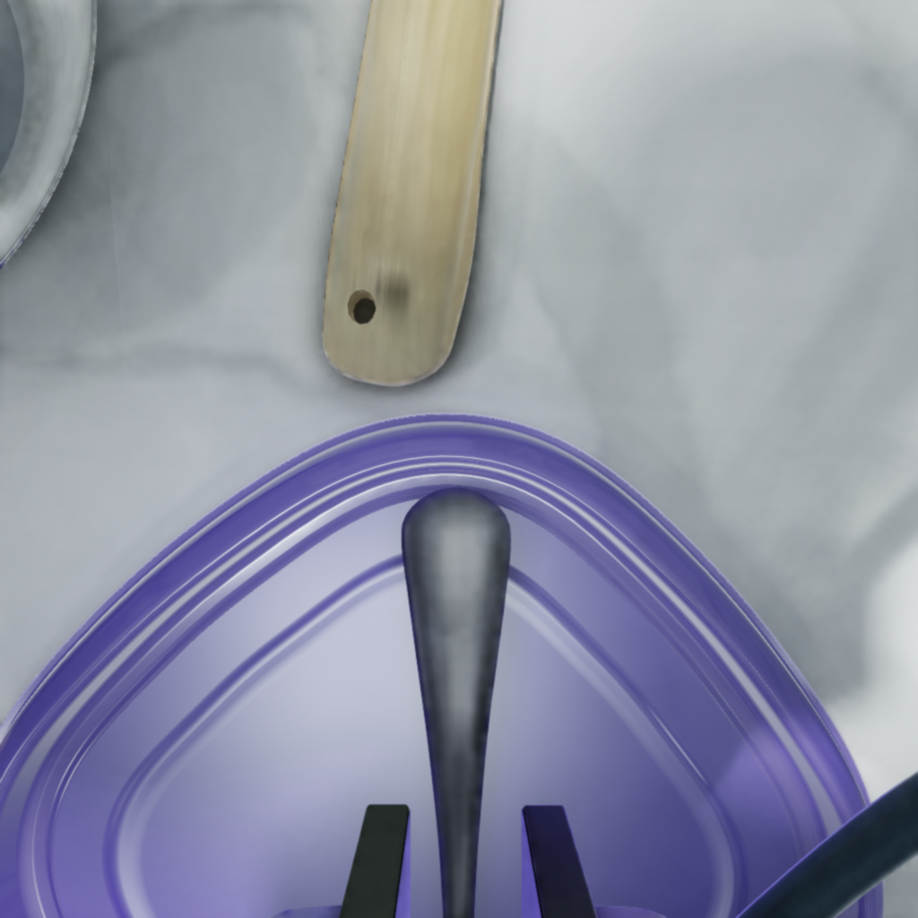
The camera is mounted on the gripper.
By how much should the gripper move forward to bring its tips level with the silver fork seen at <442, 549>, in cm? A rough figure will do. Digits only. 3
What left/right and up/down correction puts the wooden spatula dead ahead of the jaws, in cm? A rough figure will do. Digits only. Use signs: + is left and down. 1, -12
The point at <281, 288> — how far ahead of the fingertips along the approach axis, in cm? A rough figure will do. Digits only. 3
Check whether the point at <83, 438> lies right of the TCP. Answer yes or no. no
